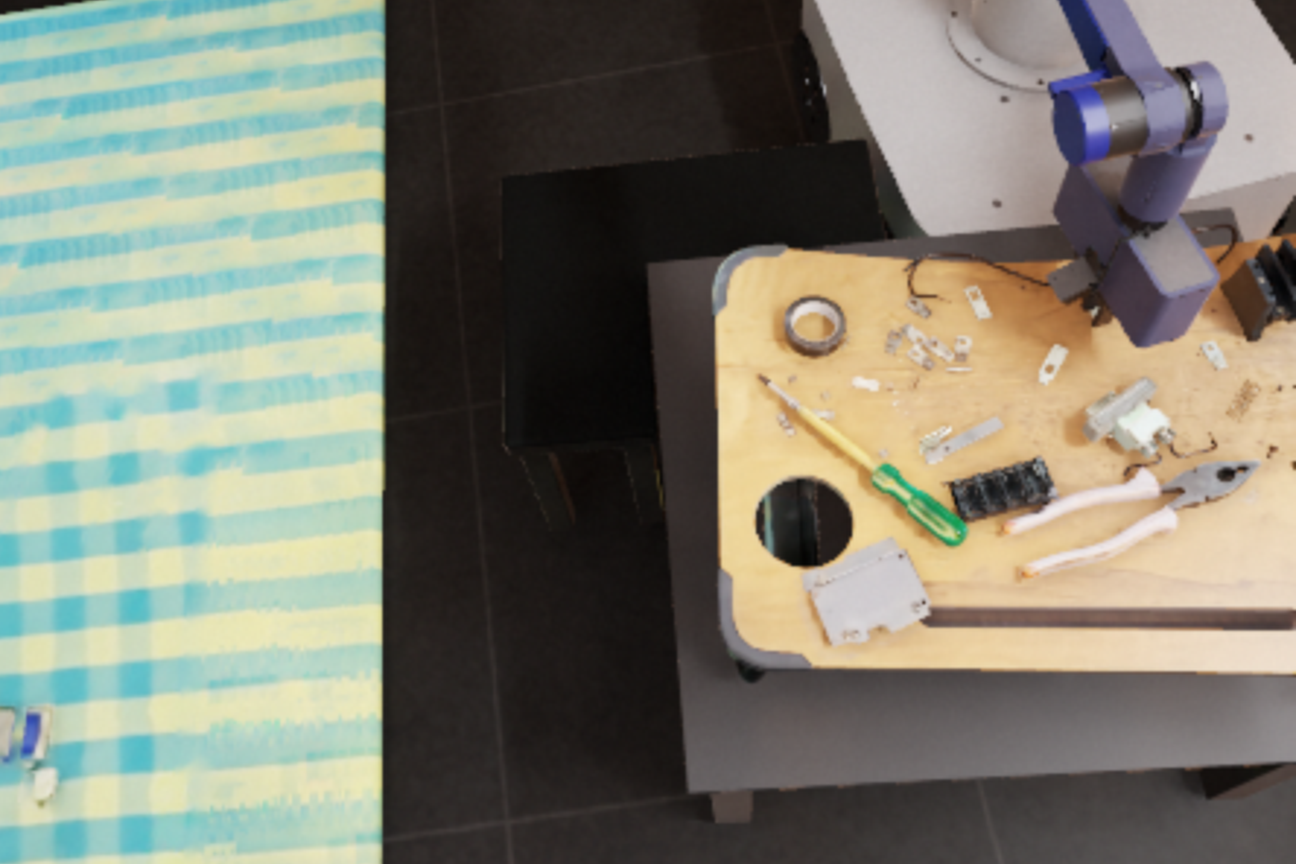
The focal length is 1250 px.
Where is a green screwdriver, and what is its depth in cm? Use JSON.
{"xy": [920, 512], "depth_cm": 102.0}
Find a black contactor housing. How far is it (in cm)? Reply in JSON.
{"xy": [1256, 305], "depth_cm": 104.6}
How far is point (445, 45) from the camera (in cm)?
229.2
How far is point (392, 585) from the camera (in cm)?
180.2
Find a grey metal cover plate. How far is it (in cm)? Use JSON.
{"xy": [856, 602], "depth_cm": 100.5}
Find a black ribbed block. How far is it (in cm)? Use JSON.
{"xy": [970, 491], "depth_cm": 103.9}
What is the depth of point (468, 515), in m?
1.84
